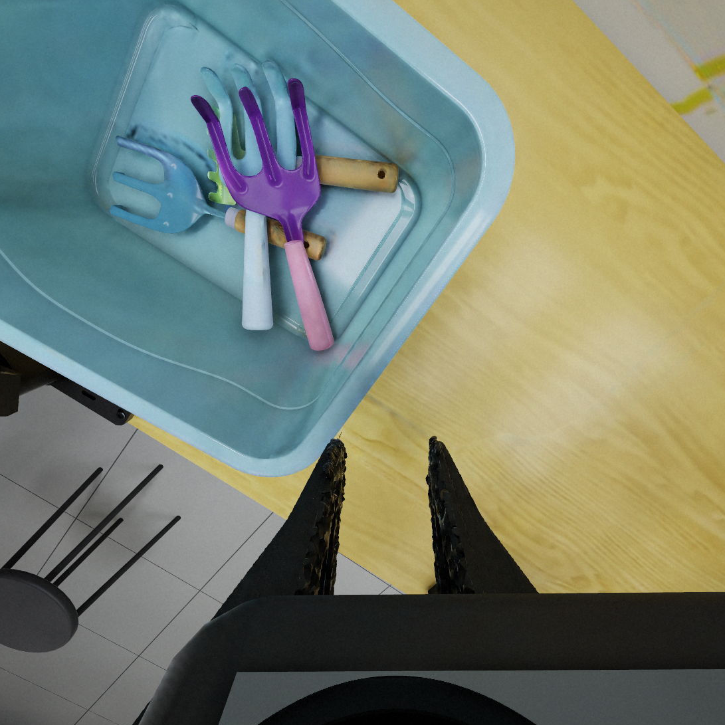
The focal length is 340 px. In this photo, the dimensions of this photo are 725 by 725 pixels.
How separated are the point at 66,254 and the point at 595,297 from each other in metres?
0.445

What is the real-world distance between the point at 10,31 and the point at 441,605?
0.378 meters

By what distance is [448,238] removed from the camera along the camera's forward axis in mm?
154

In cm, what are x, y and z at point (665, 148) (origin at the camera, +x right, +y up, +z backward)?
(26.2, 18.5, -26.7)

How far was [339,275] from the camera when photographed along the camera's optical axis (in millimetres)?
334

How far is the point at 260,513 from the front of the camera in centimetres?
145.4

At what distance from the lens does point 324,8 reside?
0.137 metres

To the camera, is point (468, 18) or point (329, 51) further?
point (468, 18)

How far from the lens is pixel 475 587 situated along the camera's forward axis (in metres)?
0.071

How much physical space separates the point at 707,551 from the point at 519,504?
0.806ft

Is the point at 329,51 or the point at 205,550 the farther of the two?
the point at 205,550

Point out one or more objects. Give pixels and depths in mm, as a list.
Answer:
- purple rake (280, 192): 280 mm
- light blue rake (260, 277): 293 mm

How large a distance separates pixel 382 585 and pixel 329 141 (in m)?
1.685

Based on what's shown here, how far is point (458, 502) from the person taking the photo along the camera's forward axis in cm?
9.1

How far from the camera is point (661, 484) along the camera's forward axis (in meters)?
0.383

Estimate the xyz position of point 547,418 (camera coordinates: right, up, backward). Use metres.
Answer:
(0.207, -0.061, -0.370)

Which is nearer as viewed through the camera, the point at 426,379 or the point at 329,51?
the point at 329,51

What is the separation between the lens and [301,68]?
8.82 inches
